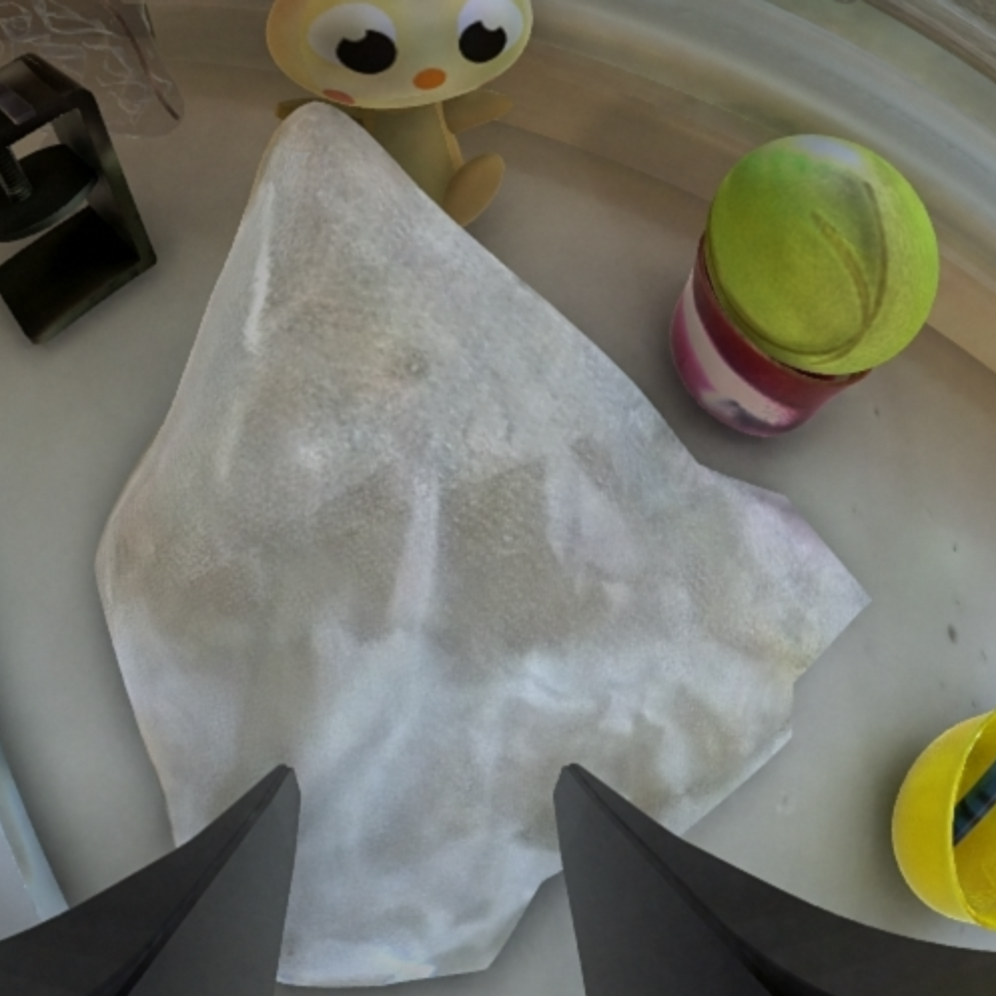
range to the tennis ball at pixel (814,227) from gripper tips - 136 millimetres
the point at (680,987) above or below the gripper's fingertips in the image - below
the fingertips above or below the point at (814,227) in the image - below
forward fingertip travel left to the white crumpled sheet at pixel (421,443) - 56 millimetres
